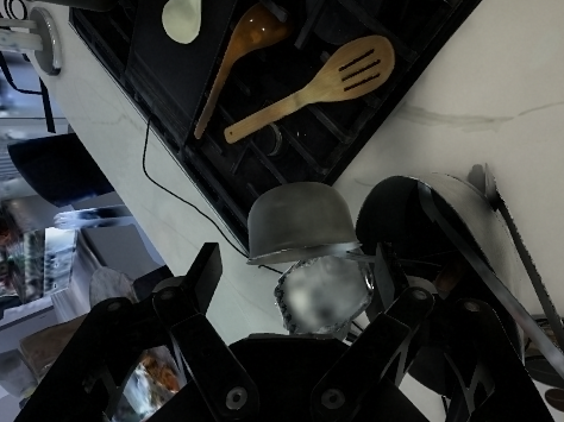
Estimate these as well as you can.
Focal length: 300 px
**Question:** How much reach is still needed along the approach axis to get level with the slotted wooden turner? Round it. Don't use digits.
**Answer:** twenty-six centimetres

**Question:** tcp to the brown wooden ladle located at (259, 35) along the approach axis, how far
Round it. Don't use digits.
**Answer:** thirty-three centimetres

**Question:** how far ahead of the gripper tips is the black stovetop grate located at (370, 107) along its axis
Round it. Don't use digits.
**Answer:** twenty-four centimetres

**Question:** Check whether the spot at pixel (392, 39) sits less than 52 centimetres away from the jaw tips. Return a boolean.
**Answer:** true

